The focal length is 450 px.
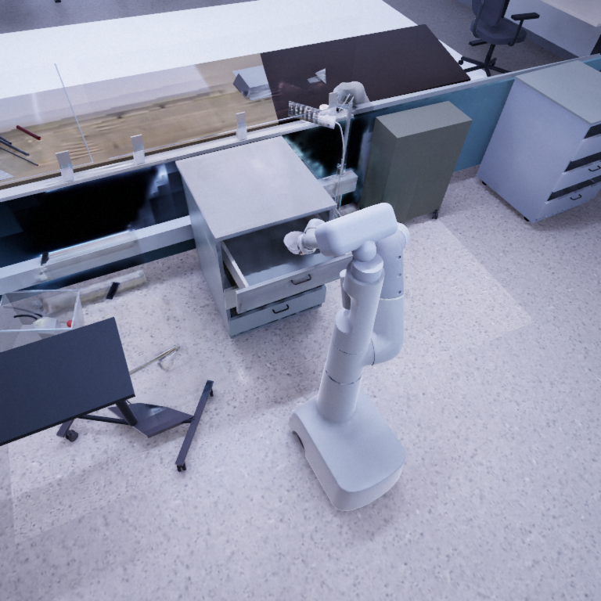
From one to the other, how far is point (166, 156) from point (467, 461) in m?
2.198

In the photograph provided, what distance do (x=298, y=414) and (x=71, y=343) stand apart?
39.89 inches

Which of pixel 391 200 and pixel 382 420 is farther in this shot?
pixel 391 200

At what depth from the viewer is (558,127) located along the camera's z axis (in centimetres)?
287.0

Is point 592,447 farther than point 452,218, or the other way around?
point 452,218

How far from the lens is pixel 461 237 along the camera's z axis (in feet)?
10.741

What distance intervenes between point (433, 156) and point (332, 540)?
7.508 feet

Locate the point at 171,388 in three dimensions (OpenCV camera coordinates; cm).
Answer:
(-70.1, 48.0, 245.3)

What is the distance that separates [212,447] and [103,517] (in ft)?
1.838

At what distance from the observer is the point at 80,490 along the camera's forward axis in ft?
6.941

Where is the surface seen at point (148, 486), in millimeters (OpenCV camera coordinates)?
(-722, 882, 2137)

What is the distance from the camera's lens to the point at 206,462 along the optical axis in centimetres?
221.5

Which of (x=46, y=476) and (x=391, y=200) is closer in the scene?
(x=46, y=476)

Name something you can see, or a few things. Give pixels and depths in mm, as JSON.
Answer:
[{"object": "cupboard", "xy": [403, 164], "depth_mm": 2824}, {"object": "rolling table", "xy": [30, 399], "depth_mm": 1569}]

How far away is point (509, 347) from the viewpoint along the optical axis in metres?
2.698

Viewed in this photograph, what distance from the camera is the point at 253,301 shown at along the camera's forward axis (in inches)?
79.23

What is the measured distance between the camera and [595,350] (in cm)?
270.9

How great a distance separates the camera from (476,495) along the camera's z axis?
7.106ft
